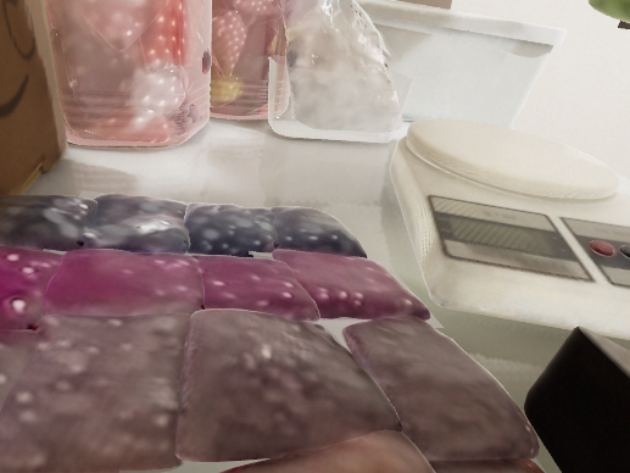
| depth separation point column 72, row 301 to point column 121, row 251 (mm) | 27 |
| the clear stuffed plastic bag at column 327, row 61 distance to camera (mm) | 352 |
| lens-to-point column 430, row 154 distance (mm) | 255 |
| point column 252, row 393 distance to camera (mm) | 101 |
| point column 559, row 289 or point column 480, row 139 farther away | point column 480, row 139 |
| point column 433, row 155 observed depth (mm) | 254 |
